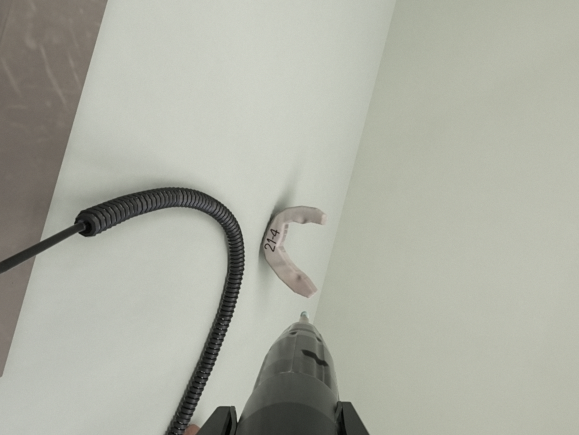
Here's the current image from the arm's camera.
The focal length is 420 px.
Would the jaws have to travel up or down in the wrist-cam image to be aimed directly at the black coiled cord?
up

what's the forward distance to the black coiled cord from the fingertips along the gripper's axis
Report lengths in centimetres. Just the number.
7.8

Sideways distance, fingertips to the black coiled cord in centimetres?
6.9 left

